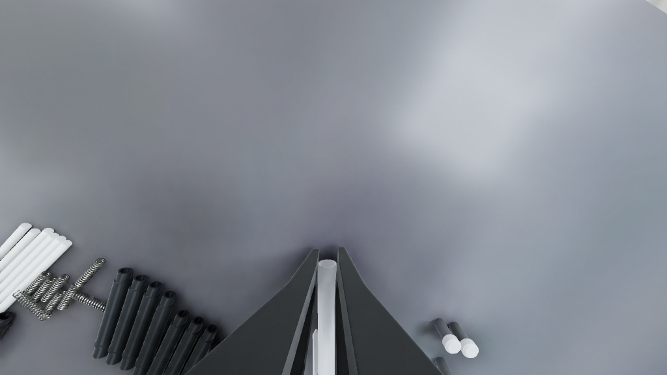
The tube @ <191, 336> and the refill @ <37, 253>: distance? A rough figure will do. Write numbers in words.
Nine centimetres
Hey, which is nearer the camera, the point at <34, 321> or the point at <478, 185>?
The point at <478, 185>
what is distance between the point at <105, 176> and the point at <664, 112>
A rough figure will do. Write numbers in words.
Twenty-seven centimetres
